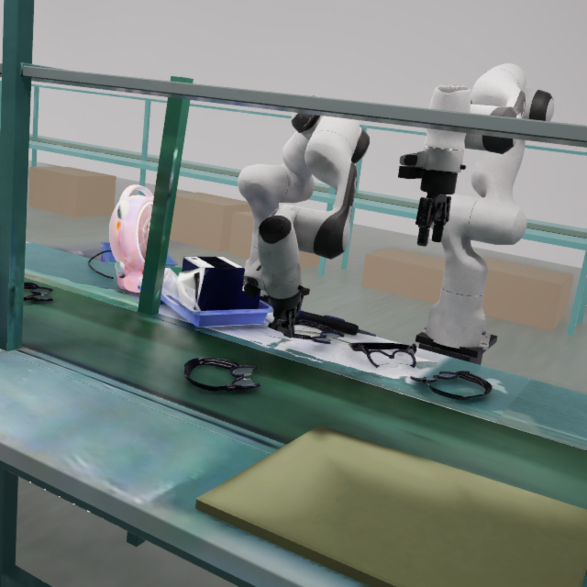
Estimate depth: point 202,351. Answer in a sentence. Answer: Measured from the camera, point 202,351 is 1.61 m away.
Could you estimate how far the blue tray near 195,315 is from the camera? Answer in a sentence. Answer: From where the picture was taken, the blue tray near 195,315 is about 1.76 m away.
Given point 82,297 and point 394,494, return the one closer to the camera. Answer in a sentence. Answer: Point 82,297 and point 394,494 differ in depth, and the closer of them is point 394,494.
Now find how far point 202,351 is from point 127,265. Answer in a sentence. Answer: The 3D distance between point 127,265 and point 202,351 comes to 0.52 m.
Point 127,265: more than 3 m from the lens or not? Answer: Nope
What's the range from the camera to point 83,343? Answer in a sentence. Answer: Relative to the camera, point 83,343 sits at a depth of 1.57 m.
